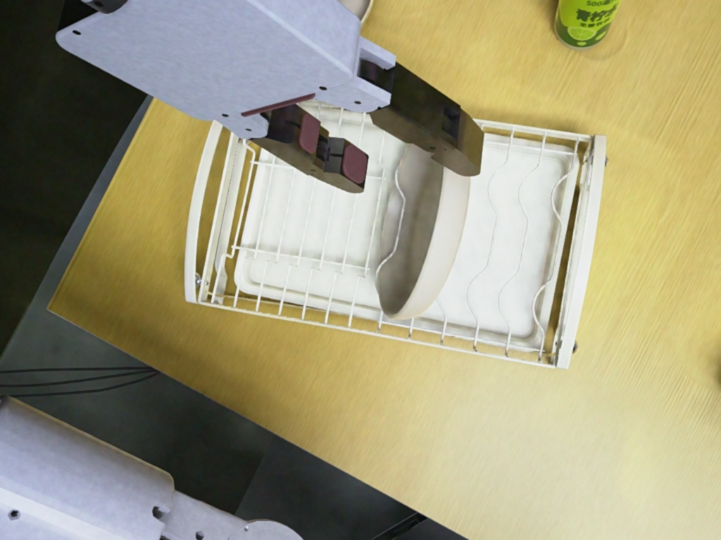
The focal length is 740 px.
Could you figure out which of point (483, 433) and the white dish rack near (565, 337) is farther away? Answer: Of the pair point (483, 433) and the white dish rack near (565, 337), the one farther out is point (483, 433).
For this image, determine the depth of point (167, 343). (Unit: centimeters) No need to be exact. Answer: Point (167, 343) is at a depth of 93 cm.
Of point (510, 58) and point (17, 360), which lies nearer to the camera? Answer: Between point (510, 58) and point (17, 360), the one that comes first in depth is point (510, 58).
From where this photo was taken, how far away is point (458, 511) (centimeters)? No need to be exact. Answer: The camera sees point (458, 511) at a depth of 86 cm.
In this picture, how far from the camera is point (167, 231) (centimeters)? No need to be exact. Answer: By my estimate, point (167, 231) is 95 cm from the camera.
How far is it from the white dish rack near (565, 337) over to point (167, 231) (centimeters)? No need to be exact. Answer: The vector from the white dish rack near (565, 337) to point (167, 231) has a length of 51 cm.
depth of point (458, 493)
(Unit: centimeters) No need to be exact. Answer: The distance between the lens and point (458, 493) is 86 cm.
